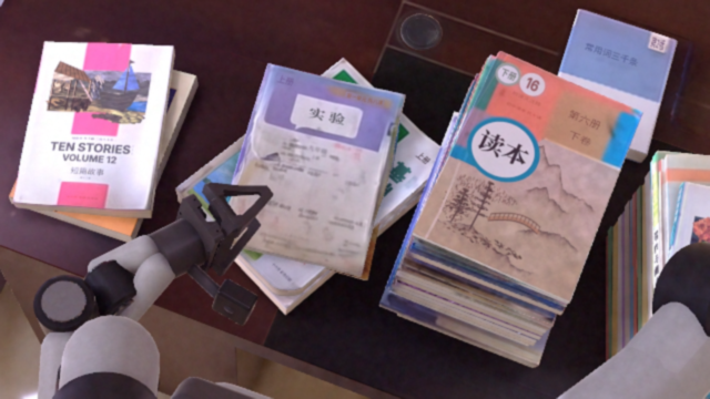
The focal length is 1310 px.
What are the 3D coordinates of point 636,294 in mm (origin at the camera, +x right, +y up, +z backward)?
(328, -110, -1529)

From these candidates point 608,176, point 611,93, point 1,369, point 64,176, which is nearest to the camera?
point 608,176

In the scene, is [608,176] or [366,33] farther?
[366,33]

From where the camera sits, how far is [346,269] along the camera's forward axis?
5.280 feet

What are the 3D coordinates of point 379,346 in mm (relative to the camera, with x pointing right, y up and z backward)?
(31, -184, -1642)

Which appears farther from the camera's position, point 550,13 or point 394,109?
point 550,13

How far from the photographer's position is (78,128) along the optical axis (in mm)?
1677

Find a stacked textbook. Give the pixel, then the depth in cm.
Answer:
[528,310], 146.7 cm

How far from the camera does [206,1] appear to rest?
1.815m

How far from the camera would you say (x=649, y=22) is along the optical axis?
1.852 m

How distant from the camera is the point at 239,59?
1.784 metres

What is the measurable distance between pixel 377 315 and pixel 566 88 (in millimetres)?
375

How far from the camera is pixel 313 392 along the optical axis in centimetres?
237.9

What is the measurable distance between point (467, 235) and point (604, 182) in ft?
0.569

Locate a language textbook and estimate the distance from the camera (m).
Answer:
(553, 173), 1.479 m

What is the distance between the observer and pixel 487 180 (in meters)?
1.467

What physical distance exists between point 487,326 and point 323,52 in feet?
1.537

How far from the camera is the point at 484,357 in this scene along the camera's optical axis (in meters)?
1.646

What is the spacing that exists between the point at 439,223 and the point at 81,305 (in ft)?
1.294
